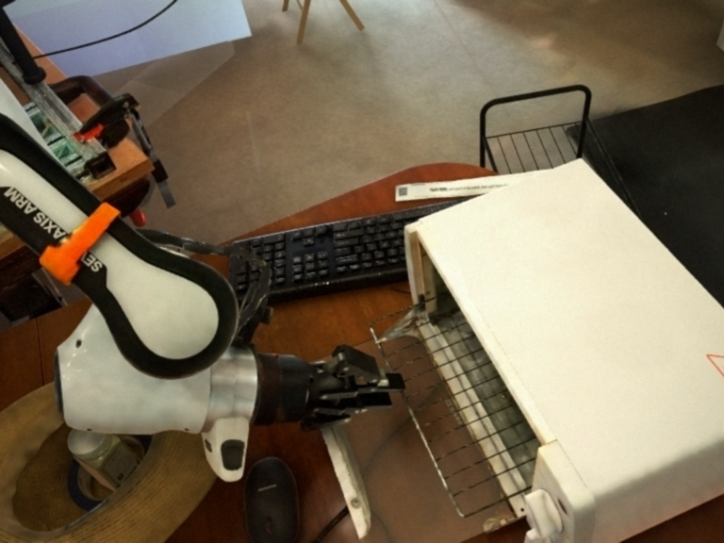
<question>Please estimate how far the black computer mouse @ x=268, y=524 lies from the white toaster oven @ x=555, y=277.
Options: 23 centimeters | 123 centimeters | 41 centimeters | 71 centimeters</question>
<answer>41 centimeters</answer>
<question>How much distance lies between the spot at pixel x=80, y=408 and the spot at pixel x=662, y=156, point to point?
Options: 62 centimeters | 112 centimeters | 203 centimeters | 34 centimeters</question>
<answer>203 centimeters</answer>
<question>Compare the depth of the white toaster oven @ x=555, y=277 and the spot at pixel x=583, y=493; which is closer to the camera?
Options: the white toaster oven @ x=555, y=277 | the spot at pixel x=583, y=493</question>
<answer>the spot at pixel x=583, y=493</answer>
